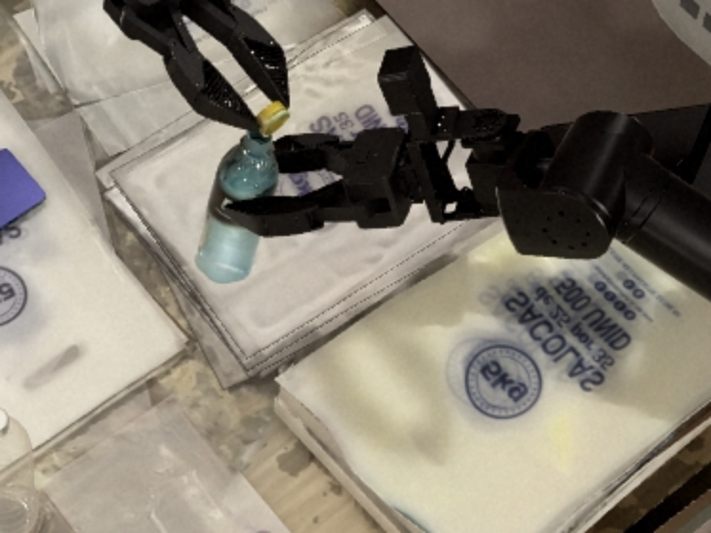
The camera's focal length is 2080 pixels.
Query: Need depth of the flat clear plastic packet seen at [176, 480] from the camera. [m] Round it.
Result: 2.0
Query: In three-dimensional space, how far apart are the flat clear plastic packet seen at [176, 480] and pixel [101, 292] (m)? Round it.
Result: 0.2
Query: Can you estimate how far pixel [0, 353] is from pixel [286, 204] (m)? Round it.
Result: 0.4
